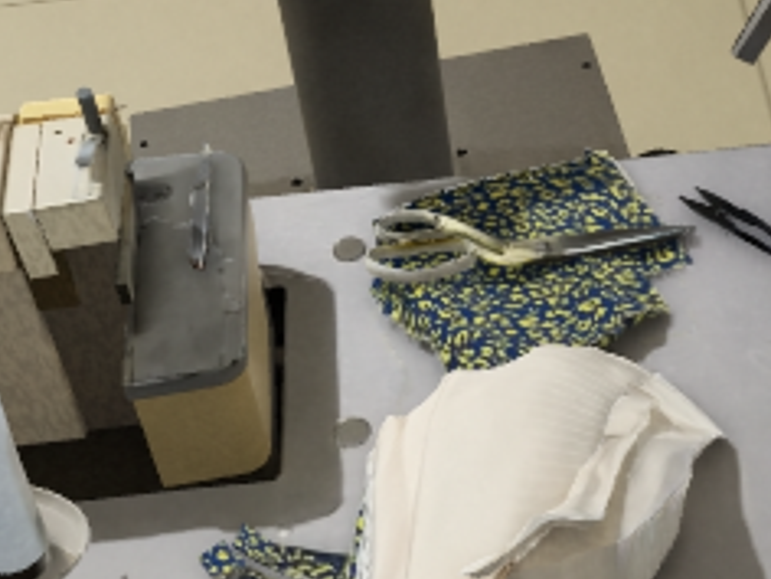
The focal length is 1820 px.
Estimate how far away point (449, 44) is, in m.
2.694
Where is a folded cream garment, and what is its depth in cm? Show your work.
Position in the image: (475, 521)
Endpoints: (356, 556), (702, 453)
Size in the image = sqrt((702 - 356)^2 + (556 - 453)^2) = 361 px
Physical size: about 22.2 cm
Depth = focal length * physical size / size in the image = 1820 * 22.2 / 361 = 111.9 cm
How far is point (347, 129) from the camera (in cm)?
176.3
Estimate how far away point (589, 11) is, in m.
2.714
